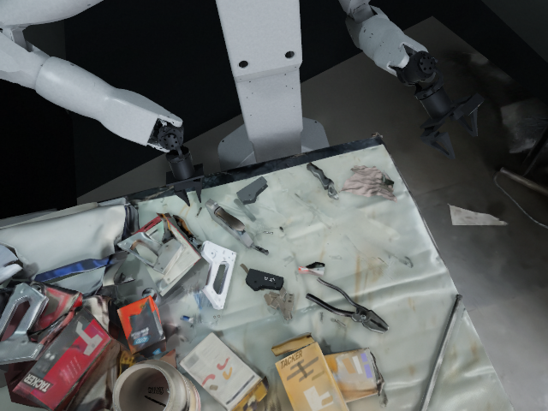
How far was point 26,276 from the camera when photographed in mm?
1176

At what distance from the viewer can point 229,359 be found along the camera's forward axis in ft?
3.514

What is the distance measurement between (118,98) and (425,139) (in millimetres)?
721

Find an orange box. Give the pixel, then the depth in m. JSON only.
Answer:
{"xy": [139, 340], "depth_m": 1.067}

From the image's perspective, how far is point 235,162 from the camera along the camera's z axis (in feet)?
6.329

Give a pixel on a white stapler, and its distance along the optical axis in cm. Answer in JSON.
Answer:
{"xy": [215, 257], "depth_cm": 118.6}

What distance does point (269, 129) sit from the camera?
1465 millimetres

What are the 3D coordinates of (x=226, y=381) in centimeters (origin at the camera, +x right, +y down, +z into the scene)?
(-10.9, 40.5, 104.7)

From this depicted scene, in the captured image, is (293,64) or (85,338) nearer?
(85,338)

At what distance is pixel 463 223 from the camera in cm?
211.1

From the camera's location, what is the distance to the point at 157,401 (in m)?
1.043

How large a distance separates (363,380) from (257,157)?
829 mm

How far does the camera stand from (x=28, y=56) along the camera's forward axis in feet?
3.360

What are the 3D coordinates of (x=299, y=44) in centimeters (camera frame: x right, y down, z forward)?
(6.3, -40.0, 112.7)

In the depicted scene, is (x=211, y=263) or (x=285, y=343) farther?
(x=211, y=263)

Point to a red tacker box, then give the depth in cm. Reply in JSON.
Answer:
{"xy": [77, 359], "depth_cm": 97.4}

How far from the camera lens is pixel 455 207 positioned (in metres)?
2.156

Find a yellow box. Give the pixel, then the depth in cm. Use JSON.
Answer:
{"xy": [307, 365], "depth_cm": 102.2}

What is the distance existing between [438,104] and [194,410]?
86.7 cm

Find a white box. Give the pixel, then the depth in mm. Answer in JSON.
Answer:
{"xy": [231, 385], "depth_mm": 1041}

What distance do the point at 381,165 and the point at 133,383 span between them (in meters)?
0.862

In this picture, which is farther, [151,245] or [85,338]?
[151,245]
